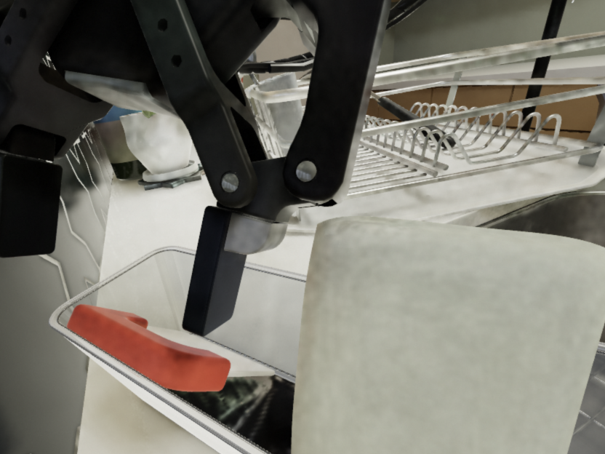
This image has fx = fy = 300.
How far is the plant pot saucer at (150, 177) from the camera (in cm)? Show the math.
Physical size ≈ 10.5 cm
Edges: (143, 178), (198, 165)
Size in the image = √((198 − 143)² + (178 − 165)²) = 57 px
Depth = focal length × physical size / size in the image = 300 × 10.5 / 57 = 55.3 cm
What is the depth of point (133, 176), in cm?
62.2
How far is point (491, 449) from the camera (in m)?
0.074
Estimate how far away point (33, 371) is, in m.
0.134
